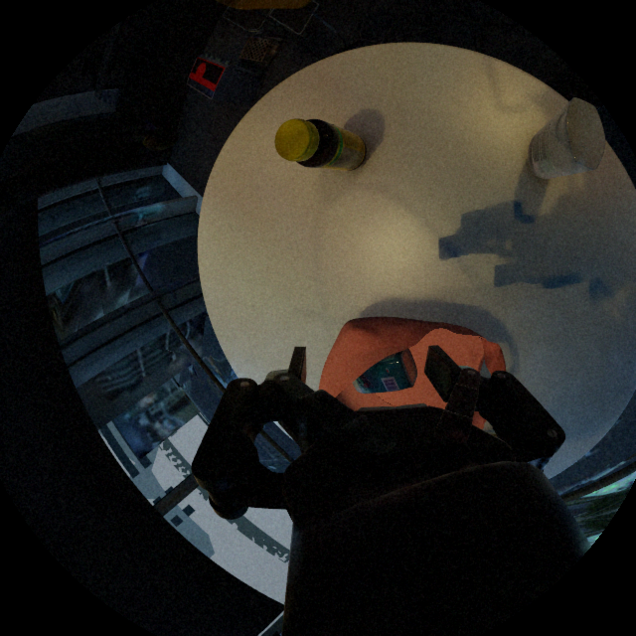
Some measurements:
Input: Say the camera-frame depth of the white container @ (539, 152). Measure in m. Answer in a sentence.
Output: The white container @ (539, 152) sits about 0.107 meters away.
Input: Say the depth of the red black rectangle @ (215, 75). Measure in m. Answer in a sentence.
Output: The red black rectangle @ (215, 75) sits about 0.933 meters away.
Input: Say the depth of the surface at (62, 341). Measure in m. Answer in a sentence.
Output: The surface at (62, 341) sits about 0.818 meters away.
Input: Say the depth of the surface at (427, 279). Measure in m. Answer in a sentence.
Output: The surface at (427, 279) sits about 0.264 meters away.
